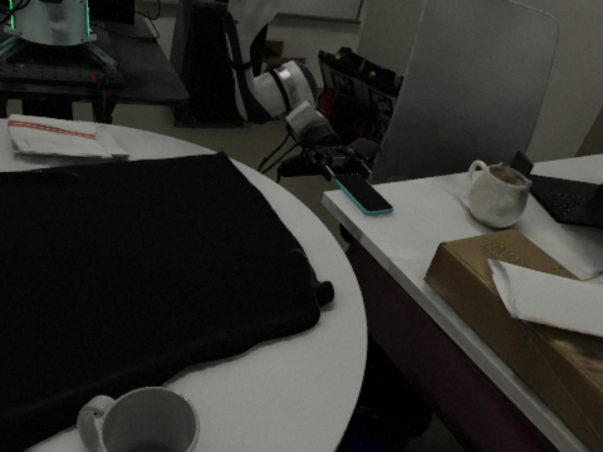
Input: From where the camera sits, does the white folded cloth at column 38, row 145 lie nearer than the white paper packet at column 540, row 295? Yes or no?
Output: No.
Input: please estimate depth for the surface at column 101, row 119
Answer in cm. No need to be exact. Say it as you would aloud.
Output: One hundred nine centimetres.
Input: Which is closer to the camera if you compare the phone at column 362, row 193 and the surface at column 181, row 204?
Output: The surface at column 181, row 204.
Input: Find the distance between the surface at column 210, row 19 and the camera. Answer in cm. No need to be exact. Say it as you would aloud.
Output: Two hundred fifty-five centimetres.
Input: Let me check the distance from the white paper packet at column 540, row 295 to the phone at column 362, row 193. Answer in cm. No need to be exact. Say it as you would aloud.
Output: Forty-two centimetres.
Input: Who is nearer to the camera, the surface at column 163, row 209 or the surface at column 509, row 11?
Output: The surface at column 163, row 209.
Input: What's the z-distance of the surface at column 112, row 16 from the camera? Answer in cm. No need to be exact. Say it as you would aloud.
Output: One hundred fifty-two centimetres.
